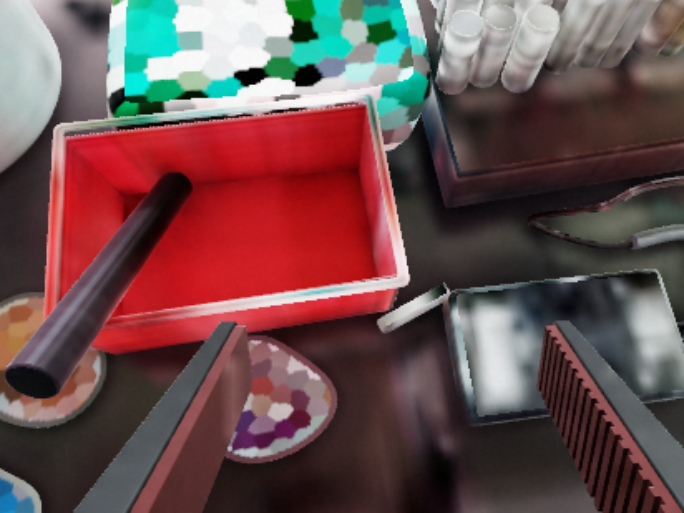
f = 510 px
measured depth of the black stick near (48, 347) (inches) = 7
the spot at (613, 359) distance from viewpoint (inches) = 9
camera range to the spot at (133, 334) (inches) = 9
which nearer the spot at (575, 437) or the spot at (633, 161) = spot at (575, 437)
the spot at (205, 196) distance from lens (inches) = 11
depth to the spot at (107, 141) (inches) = 9
